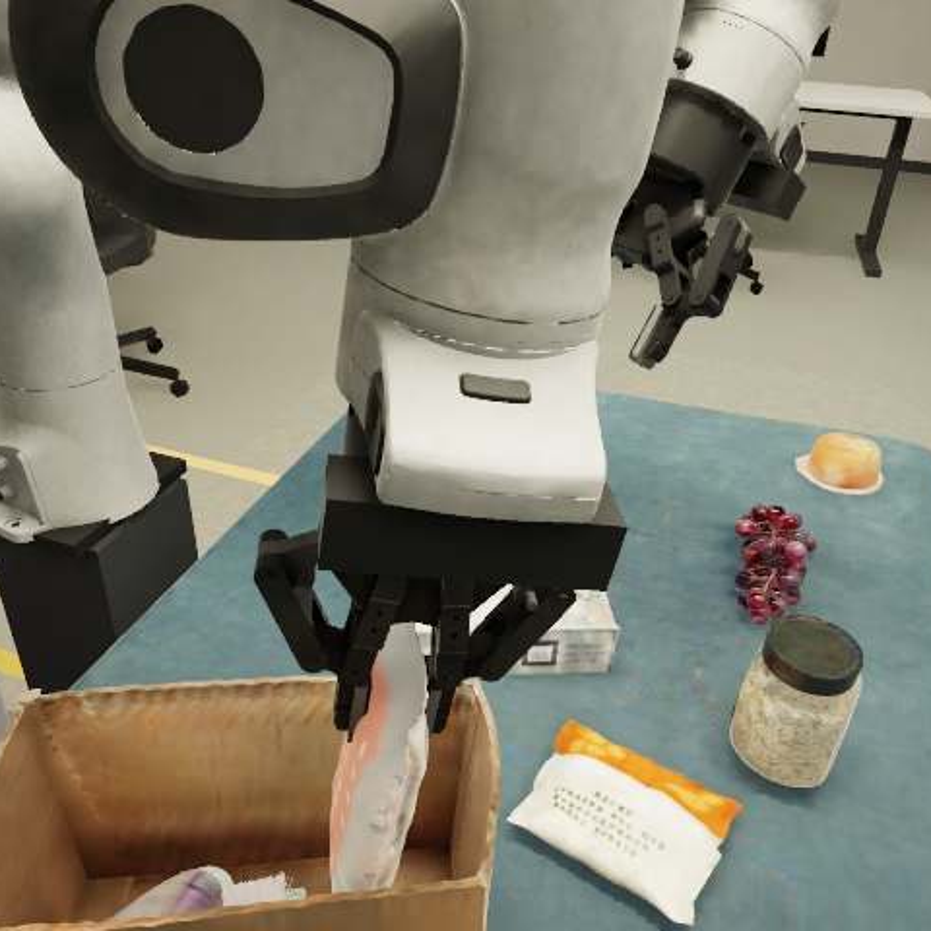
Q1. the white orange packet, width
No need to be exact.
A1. I'd put it at 0.13 metres.

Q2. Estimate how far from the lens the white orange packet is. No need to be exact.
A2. Roughly 0.56 metres.

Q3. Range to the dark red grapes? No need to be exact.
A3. It's 0.81 metres away.

